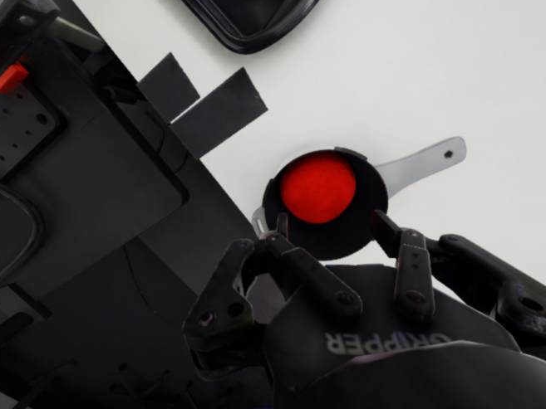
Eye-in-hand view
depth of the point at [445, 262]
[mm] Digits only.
102
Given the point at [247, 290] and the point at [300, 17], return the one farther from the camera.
point at [300, 17]
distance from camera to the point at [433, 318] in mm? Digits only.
63
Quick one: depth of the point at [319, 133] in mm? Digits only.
226
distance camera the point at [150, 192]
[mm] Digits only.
260
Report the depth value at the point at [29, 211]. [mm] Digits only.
263
